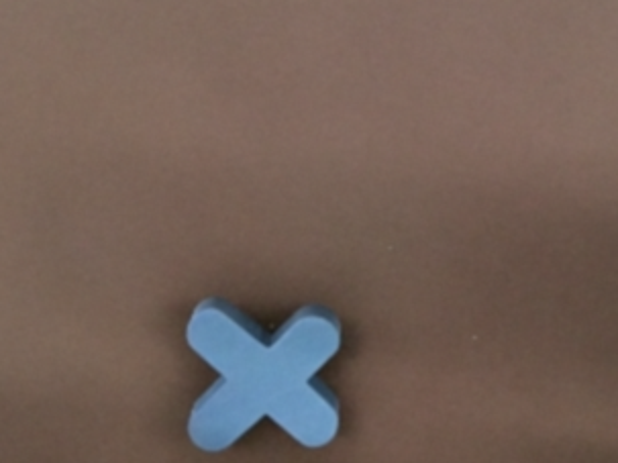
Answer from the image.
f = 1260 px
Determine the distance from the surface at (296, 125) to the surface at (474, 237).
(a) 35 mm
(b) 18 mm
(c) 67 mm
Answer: (a)
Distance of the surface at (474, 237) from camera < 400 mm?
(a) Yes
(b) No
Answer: (a)
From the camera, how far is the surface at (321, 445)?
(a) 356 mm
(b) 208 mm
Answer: (b)
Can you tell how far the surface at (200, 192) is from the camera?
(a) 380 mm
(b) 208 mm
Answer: (b)
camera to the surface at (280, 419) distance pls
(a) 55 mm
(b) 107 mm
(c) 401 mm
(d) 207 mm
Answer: (d)
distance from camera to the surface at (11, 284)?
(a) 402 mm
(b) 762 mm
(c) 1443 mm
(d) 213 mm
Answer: (d)
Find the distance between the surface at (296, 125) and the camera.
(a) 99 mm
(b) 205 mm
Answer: (b)
